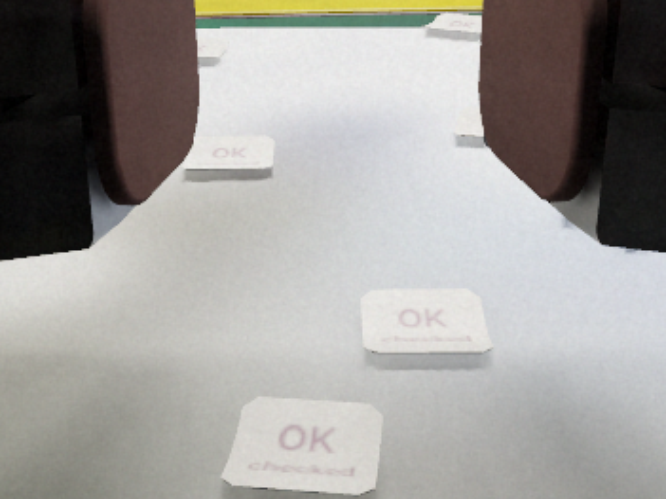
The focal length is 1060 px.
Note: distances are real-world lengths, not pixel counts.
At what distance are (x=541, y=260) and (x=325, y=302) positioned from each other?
0.044m

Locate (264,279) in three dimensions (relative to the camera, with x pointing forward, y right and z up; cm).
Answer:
(19.6, -1.3, -0.6)

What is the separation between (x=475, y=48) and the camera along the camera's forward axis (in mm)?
330

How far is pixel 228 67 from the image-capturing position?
31.6 cm

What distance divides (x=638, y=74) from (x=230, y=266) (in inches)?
4.24

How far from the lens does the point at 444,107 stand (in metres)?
0.282

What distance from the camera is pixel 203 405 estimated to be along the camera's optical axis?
0.525 ft

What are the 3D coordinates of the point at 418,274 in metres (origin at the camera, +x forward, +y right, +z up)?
(0.198, 0.016, -0.005)

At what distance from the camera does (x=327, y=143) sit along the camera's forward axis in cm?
25.9

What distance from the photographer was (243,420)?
0.153 metres

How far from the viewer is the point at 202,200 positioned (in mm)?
229

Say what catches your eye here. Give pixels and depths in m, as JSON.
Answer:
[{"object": "white label", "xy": [431, 327], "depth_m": 0.177}]

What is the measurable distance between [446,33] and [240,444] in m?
0.226

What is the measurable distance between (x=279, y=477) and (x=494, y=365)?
0.148ft

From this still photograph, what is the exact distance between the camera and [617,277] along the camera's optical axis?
0.196m
